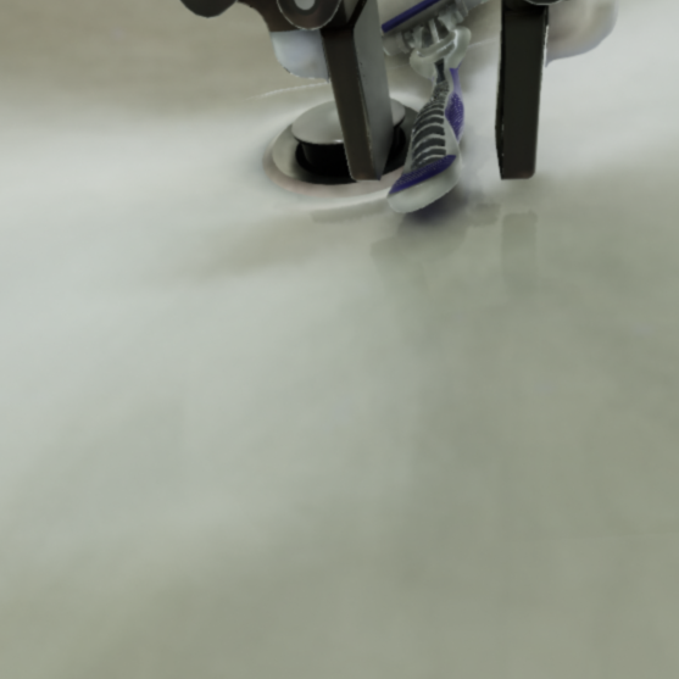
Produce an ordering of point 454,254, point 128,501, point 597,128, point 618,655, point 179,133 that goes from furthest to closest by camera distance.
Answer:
point 179,133, point 597,128, point 454,254, point 128,501, point 618,655

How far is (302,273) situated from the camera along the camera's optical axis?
12.3cm

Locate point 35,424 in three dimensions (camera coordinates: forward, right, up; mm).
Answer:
(96, -51, -14)

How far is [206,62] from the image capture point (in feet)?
0.712

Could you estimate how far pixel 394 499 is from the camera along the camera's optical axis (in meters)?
0.074

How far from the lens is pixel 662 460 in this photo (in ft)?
0.234

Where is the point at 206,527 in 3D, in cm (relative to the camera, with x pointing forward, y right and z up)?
(7.5, -1.7, -2.4)

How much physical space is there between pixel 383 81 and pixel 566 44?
4.3 cm

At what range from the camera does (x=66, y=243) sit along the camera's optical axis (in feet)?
0.488

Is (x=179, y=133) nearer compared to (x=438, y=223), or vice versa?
(x=438, y=223)

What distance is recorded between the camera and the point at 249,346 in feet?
0.345

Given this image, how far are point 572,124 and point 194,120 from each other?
13.2 cm

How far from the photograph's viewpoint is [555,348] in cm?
8.8

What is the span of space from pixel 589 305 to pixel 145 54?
18.9cm

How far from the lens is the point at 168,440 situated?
0.089 metres

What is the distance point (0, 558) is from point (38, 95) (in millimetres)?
175

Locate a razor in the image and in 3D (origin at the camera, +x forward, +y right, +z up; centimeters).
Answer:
(439, 53), at (19.5, 3.3, 9.8)

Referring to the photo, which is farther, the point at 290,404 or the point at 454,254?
the point at 454,254
